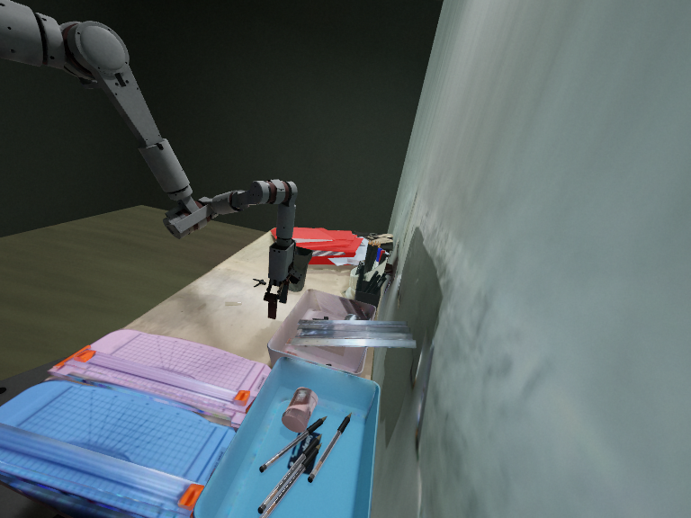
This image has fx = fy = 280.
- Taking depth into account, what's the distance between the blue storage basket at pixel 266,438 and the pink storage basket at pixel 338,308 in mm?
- I'd say 435 mm.
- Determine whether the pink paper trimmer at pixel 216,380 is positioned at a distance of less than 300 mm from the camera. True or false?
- False
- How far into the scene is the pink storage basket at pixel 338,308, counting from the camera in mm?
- 883 mm, roughly.
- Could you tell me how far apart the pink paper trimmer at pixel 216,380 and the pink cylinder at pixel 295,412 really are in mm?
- They're about 191 mm apart.
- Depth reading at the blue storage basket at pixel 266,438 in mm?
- Maybe 499 mm.
